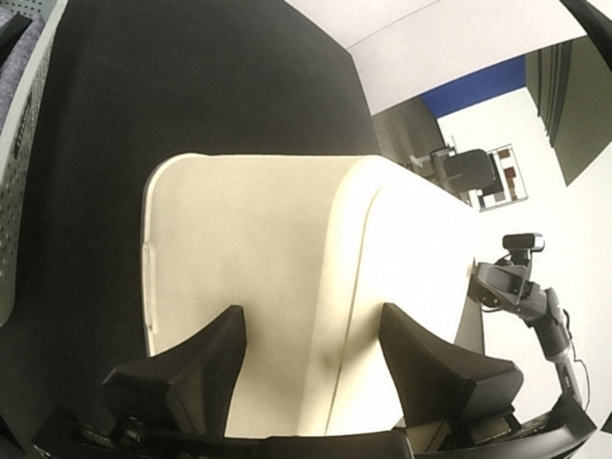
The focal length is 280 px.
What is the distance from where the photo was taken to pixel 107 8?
26.8 cm

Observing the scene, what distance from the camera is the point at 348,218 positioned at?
0.313 feet

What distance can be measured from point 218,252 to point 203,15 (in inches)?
22.26

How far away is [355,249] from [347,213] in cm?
1.4

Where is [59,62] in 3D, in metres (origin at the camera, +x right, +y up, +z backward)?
(-0.328, 0.222, -0.217)

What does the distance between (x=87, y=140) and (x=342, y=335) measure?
0.347 metres

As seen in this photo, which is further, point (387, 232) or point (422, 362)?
point (387, 232)

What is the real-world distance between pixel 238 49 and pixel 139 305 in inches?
20.29

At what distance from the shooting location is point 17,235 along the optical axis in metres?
0.159

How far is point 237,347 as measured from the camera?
10.5 cm

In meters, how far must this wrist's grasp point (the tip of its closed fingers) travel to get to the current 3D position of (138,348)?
0.249

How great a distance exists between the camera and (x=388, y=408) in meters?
0.169

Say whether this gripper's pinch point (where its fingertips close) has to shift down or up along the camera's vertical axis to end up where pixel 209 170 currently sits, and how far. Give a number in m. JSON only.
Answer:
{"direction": "up", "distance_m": 0.077}

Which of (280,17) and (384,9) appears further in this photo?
(384,9)

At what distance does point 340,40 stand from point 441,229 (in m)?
1.169

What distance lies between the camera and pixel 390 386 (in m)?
0.158

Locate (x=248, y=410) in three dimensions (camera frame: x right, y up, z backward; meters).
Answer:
(-0.030, -0.095, -0.123)

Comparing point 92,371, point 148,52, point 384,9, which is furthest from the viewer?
point 384,9

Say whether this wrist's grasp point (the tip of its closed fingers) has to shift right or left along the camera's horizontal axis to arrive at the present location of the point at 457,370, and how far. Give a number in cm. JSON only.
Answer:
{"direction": "right", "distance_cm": 3.6}

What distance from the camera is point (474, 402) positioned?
52 millimetres

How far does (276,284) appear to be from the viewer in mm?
108

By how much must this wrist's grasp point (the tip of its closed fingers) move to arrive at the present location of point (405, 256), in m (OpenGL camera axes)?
(0.046, 0.028, -0.010)

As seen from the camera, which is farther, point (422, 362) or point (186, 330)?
point (186, 330)

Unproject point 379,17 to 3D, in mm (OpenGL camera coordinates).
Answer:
(301, 867, -878)

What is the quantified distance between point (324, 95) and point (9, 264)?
0.757m

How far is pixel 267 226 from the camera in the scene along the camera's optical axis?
0.112 m

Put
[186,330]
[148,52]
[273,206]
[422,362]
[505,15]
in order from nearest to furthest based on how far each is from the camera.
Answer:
[422,362] < [273,206] < [186,330] < [148,52] < [505,15]
